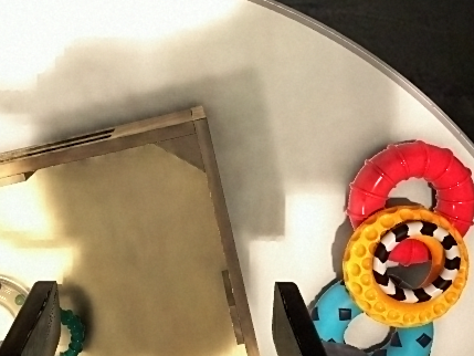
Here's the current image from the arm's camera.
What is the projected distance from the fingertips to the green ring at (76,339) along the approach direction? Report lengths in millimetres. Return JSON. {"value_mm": 168}
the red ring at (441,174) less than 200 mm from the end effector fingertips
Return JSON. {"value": false}
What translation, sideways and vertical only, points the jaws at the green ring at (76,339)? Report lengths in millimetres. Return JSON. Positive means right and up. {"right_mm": -75, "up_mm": -155}
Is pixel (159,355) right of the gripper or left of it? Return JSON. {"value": "left"}
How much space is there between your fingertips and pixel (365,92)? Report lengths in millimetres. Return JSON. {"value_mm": 250}
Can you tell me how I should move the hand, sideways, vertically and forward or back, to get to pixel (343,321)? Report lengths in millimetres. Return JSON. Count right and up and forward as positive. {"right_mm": 128, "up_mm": -133, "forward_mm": 160}
